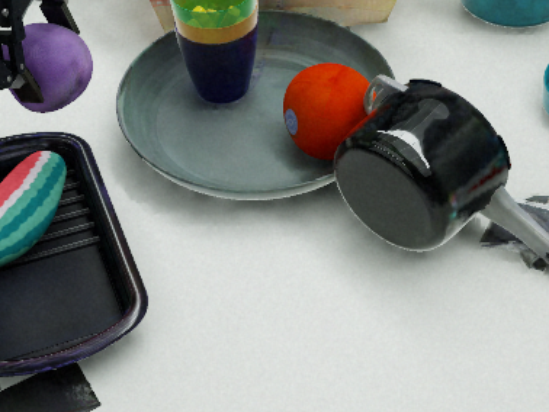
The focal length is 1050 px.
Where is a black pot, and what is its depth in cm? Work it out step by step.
Position in the image: (379, 166)
Edges: (448, 240), (467, 101)
Apparent size = √((467 − 448)² + (240 − 101)²) = 140 px
Real size ≈ 10.5 cm
Depth = focal length × real size / apparent size = 1050 × 10.5 / 140 = 78.8 cm
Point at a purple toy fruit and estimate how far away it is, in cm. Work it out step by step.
Position in the image: (61, 50)
Edges: (42, 113), (64, 27)
Apparent size = √((64 − 42)² + (113 − 27)²) = 89 px
Real size ≈ 7.2 cm
Depth = focal length × real size / apparent size = 1050 × 7.2 / 89 = 84.9 cm
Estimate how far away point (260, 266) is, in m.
0.840
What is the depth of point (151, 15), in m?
1.113
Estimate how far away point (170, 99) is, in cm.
99.7
